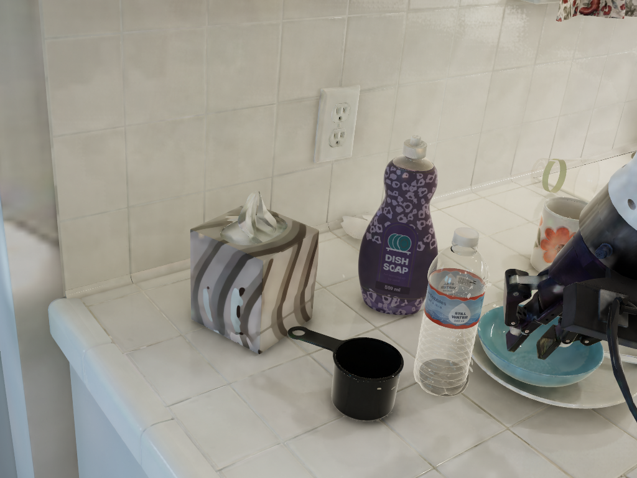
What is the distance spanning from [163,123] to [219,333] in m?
0.274

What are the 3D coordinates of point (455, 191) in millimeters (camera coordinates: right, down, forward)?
(250, -87, 1386)

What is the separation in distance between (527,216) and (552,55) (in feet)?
1.003

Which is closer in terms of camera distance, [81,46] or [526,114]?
[81,46]

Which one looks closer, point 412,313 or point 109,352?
point 109,352

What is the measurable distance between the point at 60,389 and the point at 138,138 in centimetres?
36.9

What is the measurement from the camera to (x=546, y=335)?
2.607 feet

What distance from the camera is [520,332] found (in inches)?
30.32

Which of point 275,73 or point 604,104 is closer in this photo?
point 275,73

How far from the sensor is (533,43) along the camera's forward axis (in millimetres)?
1341

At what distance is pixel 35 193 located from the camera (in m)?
0.904

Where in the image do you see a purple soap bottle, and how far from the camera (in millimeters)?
(400,239), 971 millimeters

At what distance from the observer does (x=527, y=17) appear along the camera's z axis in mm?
1302

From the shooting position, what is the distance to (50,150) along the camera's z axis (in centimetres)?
89.3

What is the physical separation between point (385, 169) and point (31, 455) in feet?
2.079

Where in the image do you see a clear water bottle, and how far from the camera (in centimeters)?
(443,326), 82.5 centimeters

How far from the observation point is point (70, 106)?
0.883 m

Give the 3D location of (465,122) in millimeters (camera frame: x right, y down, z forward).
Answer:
(255, -202, 1321)

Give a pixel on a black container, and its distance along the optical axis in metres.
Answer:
[370, 366], 0.872 metres

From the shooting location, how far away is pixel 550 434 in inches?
32.75
